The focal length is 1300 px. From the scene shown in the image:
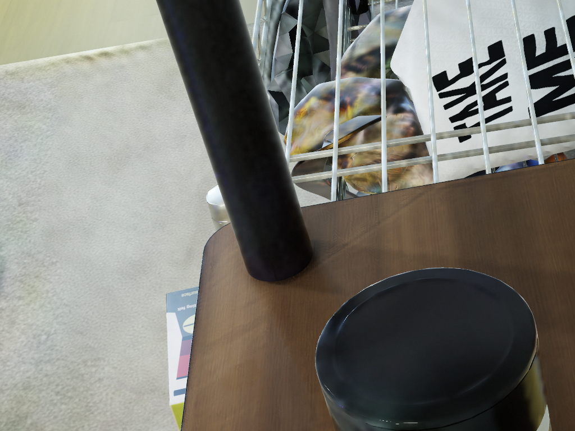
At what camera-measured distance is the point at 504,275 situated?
50.7cm

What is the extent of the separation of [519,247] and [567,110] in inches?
29.29

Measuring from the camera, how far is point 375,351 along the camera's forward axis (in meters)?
0.319

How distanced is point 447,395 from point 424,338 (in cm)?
2.1

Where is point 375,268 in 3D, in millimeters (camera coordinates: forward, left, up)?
(529, -36, -22)

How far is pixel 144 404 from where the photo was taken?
2.069 m

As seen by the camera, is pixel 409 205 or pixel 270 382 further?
pixel 409 205

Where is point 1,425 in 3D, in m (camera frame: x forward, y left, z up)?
(2.099, 0.459, -0.338)

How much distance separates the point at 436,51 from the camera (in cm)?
133.8

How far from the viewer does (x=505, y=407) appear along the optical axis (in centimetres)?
30.2

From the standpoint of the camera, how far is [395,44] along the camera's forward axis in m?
1.417

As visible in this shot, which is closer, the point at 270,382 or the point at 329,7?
the point at 270,382

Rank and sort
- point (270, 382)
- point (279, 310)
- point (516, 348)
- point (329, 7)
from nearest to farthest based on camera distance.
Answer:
point (516, 348)
point (270, 382)
point (279, 310)
point (329, 7)

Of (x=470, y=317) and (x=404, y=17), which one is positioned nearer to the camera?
(x=470, y=317)

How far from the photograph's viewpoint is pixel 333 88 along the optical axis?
4.406ft

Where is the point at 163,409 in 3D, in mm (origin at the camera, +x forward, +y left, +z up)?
(2052, 196, -305)

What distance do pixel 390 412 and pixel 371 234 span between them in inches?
9.79

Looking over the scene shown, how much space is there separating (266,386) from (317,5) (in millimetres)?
1189

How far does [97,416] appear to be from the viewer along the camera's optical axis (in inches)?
81.51

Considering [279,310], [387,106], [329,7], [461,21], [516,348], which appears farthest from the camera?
[329,7]

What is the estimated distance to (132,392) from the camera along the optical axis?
2099 mm

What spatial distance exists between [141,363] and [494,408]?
1887 mm

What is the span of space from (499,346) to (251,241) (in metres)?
0.227
